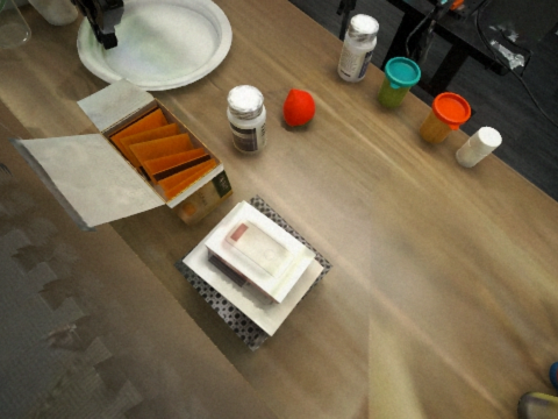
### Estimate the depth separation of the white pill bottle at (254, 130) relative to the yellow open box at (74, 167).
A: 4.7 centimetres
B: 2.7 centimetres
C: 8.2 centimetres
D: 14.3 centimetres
C

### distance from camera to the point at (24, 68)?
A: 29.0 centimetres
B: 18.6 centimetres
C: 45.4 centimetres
C

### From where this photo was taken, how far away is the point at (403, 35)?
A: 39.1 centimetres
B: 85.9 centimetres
B

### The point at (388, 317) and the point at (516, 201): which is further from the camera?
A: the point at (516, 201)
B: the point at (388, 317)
A

